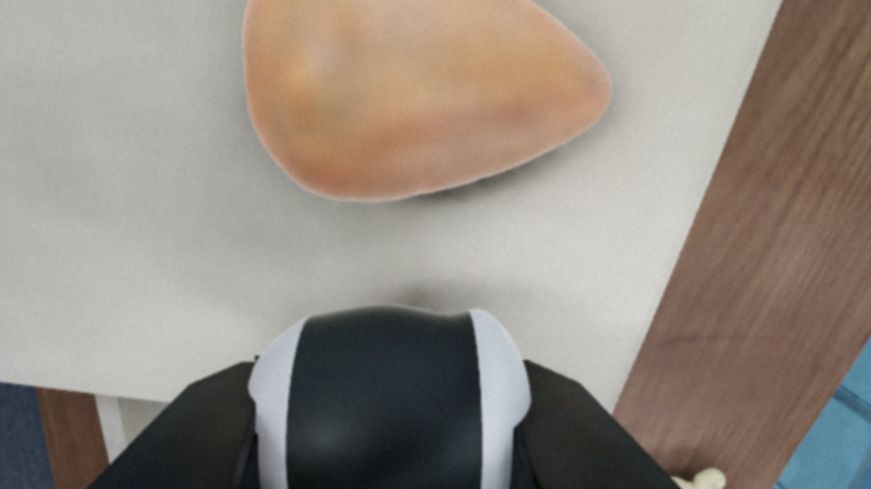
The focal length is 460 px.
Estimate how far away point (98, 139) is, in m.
0.082
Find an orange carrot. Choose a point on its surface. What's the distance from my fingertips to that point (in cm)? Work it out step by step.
Where the fingertips would meet: pixel (394, 414), depth ≈ 7.5 cm
Orange carrot: pixel (340, 84), depth ≈ 4.7 cm
Forward = object depth - fingertip depth = 4.7 - 7.5 = -2.8 cm
Right of the fingertips ≈ -0.4 cm
Down from the fingertips ≈ -4.1 cm
Total distance = √(forward² + right² + down²) = √((-2.8)² + (-0.4)² + (-4.1)²) = 5.0 cm
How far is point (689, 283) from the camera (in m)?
0.204
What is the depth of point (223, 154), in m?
0.083
